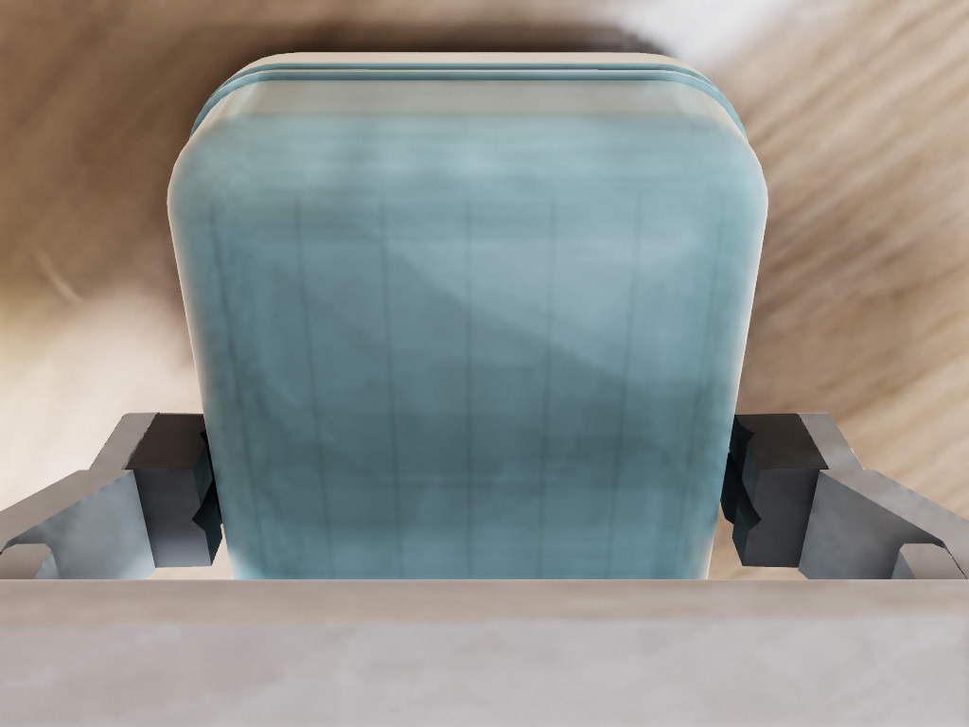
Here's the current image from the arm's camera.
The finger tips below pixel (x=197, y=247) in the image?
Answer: Yes.
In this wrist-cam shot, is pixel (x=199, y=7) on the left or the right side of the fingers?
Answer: Left.
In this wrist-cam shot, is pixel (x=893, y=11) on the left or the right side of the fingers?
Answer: Right.
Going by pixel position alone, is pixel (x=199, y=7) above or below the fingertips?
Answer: Above.
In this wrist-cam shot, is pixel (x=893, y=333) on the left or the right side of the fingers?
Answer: Right.
